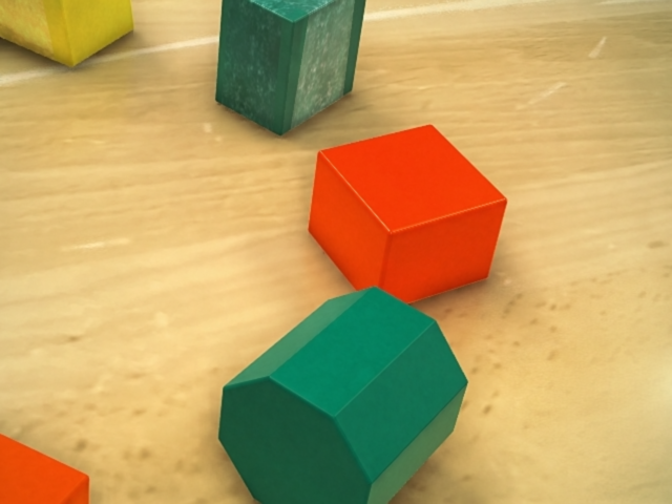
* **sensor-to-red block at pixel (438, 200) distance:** 11.6 inches
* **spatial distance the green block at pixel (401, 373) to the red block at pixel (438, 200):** 2.8 inches
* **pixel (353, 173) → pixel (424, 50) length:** 4.8 inches
